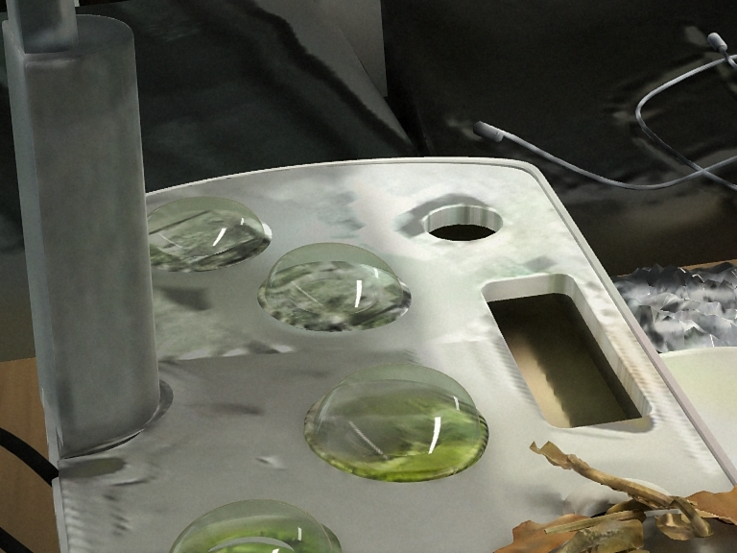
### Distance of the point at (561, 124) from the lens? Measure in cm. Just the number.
129.9

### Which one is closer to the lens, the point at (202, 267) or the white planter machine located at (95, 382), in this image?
white planter machine located at (95, 382)

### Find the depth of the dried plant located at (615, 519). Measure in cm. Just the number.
44.9

